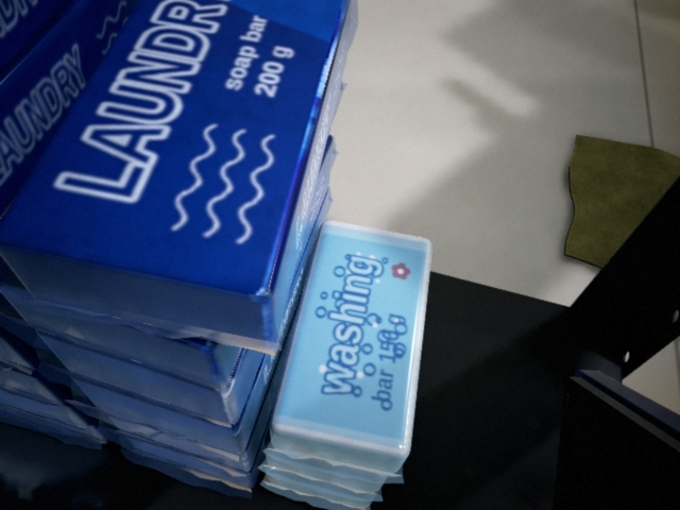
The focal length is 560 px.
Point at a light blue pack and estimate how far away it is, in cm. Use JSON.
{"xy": [363, 436], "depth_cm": 19.5}
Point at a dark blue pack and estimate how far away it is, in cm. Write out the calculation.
Location: (205, 129)
Endpoints: (61, 124), (315, 184)
Span in pixels = sqrt((315 - 61)**2 + (184 - 124)**2) = 261 px
True span ~ 6.4 cm
Distance from the camera = focal length * true span / span in pixels = 560 * 6.4 / 261 = 13.7 cm
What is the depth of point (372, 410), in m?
0.200
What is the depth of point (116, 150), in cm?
13.4
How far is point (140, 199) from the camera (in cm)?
12.6
